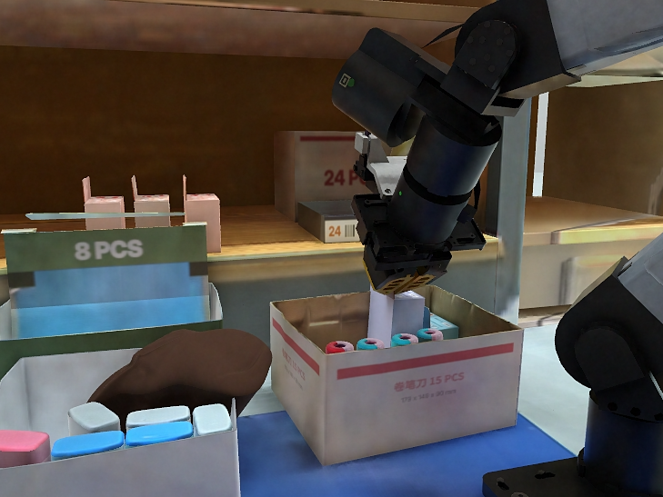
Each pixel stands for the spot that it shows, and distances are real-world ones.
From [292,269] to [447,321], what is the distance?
173 mm

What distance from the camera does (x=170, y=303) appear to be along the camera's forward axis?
586 millimetres

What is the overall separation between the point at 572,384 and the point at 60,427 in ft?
1.555

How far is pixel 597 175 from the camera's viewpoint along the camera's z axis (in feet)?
3.366

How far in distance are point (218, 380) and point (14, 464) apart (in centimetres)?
12.0

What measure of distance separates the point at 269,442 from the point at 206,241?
8.87 inches

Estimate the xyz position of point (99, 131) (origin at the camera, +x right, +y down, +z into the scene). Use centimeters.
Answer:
(-36.3, -18.4, 93.3)

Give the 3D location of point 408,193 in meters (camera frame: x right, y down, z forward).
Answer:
(0.059, -0.042, 0.454)

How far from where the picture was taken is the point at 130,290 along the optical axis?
0.575m

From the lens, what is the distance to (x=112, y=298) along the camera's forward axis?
57.1 centimetres

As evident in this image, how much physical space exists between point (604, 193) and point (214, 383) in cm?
85.4

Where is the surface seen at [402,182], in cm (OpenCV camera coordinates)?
(5.5, -5.2, 46.1)

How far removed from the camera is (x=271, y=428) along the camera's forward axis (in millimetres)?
512

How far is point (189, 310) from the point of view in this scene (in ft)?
1.938

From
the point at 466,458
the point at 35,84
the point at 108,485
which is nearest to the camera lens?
the point at 108,485

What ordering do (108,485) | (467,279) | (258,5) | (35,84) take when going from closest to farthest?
(108,485), (258,5), (467,279), (35,84)

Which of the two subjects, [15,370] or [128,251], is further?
[128,251]

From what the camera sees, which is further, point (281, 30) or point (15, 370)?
point (281, 30)

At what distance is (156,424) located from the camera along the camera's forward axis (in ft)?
1.149

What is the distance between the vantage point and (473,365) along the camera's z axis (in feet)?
1.585

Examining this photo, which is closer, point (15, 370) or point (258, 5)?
point (15, 370)

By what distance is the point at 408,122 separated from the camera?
0.442 m

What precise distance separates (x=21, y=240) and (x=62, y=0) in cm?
23.1
